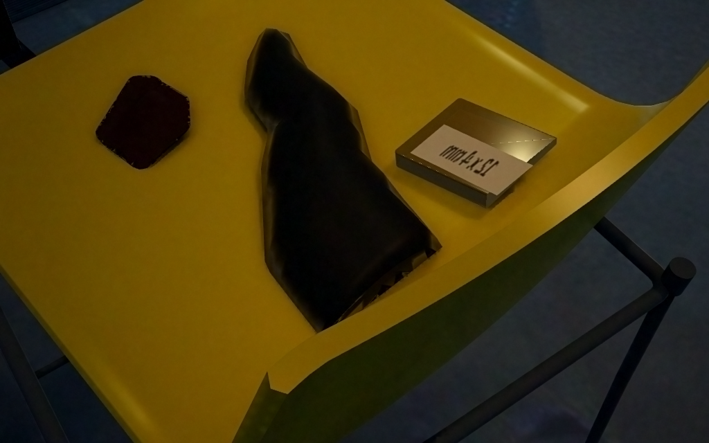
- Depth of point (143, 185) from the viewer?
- It's 56.0 cm away.
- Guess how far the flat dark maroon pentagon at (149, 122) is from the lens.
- 58.5 cm, roughly.
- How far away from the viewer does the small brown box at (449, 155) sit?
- 55.1 cm.
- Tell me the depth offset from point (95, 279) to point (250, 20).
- Around 16.2 cm, I think.
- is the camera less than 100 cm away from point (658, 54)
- no
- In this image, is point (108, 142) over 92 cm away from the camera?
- no
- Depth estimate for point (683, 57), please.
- 177.4 cm or so.
